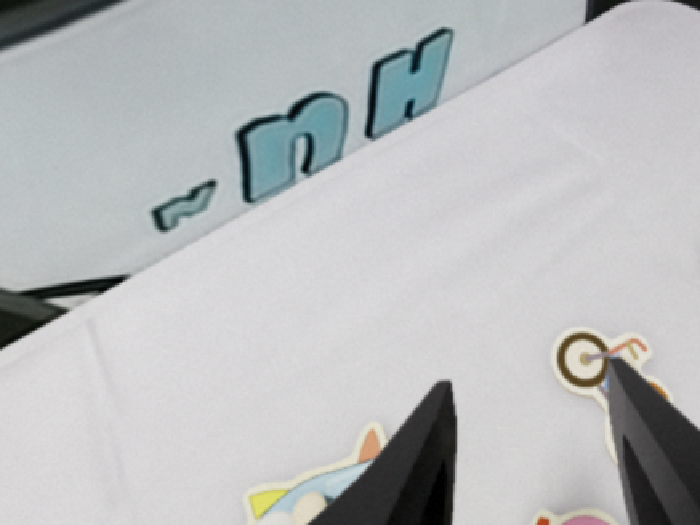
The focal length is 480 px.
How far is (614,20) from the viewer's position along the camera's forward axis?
1.091 ft

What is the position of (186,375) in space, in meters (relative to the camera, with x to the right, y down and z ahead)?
(-0.066, 0.048, 0.291)

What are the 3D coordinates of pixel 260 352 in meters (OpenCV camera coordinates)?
(-0.034, 0.039, 0.283)

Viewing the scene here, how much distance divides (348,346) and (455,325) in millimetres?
54

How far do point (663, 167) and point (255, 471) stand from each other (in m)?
0.264

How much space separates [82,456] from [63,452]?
0.40 inches

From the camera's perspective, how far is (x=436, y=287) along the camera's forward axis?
0.265m

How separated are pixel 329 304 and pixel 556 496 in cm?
14.4

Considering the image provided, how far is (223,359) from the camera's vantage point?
0.288 meters

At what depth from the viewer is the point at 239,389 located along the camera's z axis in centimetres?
27.6

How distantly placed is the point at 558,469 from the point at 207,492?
147 mm

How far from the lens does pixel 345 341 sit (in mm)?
269

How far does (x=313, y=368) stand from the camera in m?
0.268

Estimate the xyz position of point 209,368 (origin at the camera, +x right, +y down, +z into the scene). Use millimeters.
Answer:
(-57, 45, 288)

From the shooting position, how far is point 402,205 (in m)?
0.302

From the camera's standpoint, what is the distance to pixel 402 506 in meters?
0.074

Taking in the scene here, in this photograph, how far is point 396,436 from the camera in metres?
0.089

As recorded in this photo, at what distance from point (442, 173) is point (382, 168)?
4.2 cm
